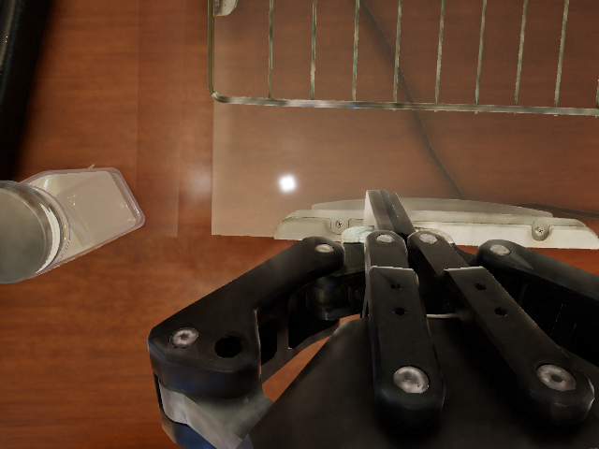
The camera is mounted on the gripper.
### Is the separation between the silver jar lid and the tool tip below 7 cm? Write 1 for yes and 0 for no.
0

### Is the separation between the spot at <32, 61> and the tool tip below 10 cm? Write 1 for yes and 0 for no.
0

### Is the separation between the spot at <15, 137> and the tool tip below 30 cm? Write 1 for yes and 0 for no.
1

### Is the separation between the spot at <36, 222> and the tool tip below 25 cm? Write 1 for yes and 0 for no.
1

